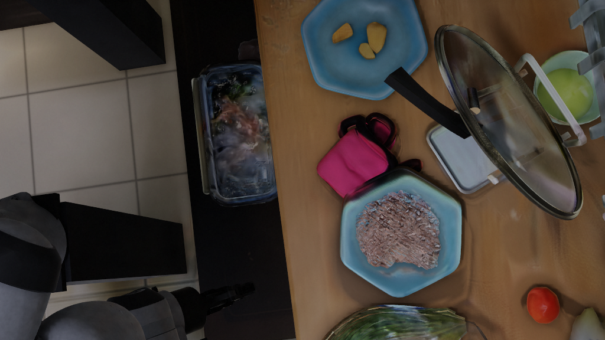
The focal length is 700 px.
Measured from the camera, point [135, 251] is 1.55 m away.
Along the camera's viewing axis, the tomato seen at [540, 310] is 1.07 m out.
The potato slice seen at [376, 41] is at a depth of 1.18 m.
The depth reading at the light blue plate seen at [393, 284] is 1.13 m.
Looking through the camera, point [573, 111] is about 1.14 m away.
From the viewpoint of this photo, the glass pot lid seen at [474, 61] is 0.99 m away.
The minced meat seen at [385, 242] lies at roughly 1.12 m from the camera.
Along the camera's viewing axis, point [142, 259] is 1.59 m out.
